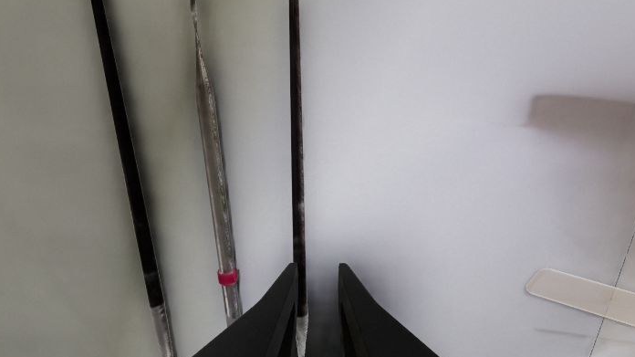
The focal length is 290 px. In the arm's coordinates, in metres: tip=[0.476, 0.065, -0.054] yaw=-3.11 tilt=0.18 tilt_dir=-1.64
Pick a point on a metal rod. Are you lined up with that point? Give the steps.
Metal rod: at (207, 114)
Going straight down, the gripper lands at: (317, 262)
Error right in the image ~ -0.039 m
Error up in the image ~ 0.063 m
Image right, in the arm's axes = (cos(yaw), sin(yaw)) = (cos(-3.11), sin(-3.11)) = (-1.000, -0.032)
Image up, in the arm's axes = (-sin(yaw), cos(yaw)) = (0.032, -1.000)
Move = error right * image right + error up * image up = -0.039 * (-1.000, -0.032) + 0.063 * (0.032, -1.000) = (0.041, -0.062) m
New position = tip + move = (0.476, 0.065) + (0.041, -0.062) = (0.517, 0.003) m
Distance to move = sqrt(0.041**2 + (-0.062)**2) = 0.074 m
Lined up (within 0.02 m)? 0.074 >= 0.02, so no
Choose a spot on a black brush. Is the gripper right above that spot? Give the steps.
Black brush: at (108, 63)
Going straight down, the gripper lands at: (317, 262)
Error right in the image ~ -0.072 m
Error up in the image ~ 0.080 m
Image right, in the arm's axes = (cos(yaw), sin(yaw)) = (cos(-3.11), sin(-3.11)) = (-1.000, -0.032)
Image up, in the arm's axes = (-sin(yaw), cos(yaw)) = (0.032, -1.000)
Move = error right * image right + error up * image up = -0.072 * (-1.000, -0.032) + 0.080 * (0.032, -1.000) = (0.075, -0.078) m
New position = tip + move = (0.476, 0.065) + (0.075, -0.078) = (0.551, -0.013) m
Distance to move = sqrt(0.075**2 + (-0.078)**2) = 0.108 m
Lined up (within 0.02 m)? 0.108 >= 0.02, so no
